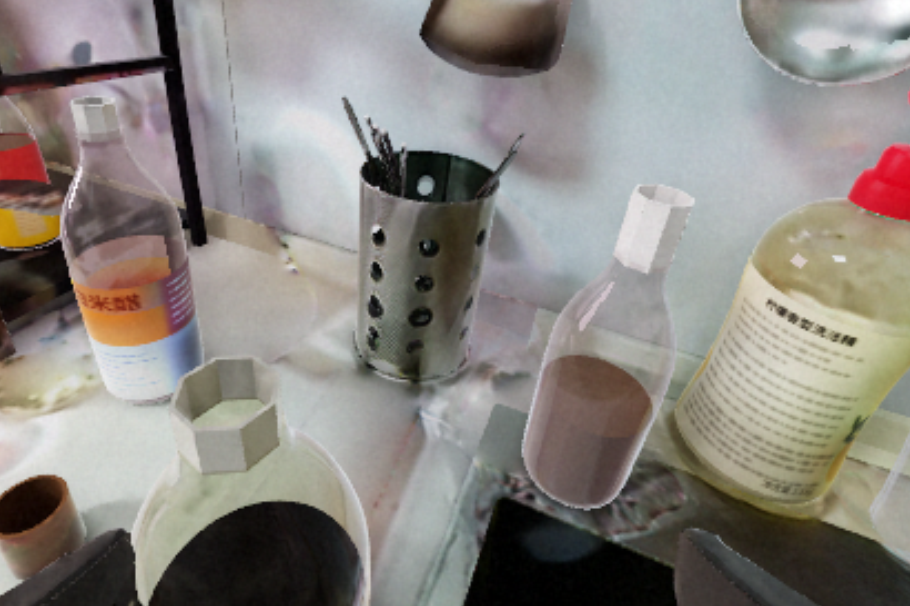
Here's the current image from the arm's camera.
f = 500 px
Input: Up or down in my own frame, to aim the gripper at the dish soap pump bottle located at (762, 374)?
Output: down
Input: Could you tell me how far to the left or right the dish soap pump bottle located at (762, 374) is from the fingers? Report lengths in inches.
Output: right: 8.2
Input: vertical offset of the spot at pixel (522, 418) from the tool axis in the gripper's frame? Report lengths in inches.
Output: down: 5.8
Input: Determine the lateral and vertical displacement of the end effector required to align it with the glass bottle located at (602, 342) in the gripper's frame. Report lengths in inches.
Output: right: 3.8; down: 1.6
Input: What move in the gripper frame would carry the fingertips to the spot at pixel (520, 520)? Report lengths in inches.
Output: right: 2.6; down: 7.1; forward: 7.7
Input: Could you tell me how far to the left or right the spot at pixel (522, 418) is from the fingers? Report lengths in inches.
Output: right: 3.1
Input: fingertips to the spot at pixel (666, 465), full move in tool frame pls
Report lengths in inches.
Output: right: 6.8; down: 6.4; forward: 8.9
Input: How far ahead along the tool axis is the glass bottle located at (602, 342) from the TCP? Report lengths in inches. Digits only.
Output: 6.6
